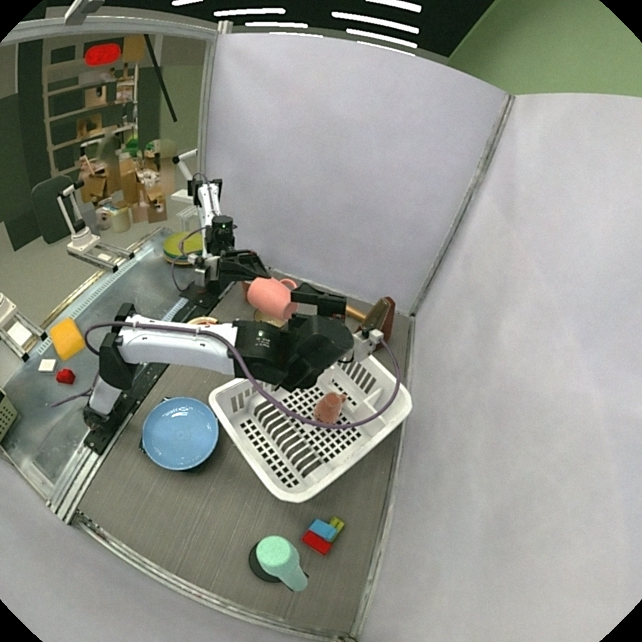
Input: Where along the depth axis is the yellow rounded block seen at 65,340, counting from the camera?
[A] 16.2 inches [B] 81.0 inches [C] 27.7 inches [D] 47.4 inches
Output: [C]
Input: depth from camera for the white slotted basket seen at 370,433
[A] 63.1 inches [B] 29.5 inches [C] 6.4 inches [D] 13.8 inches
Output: [B]
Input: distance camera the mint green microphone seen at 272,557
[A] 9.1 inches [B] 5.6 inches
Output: [A]
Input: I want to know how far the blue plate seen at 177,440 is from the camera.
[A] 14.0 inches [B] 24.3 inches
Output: [B]
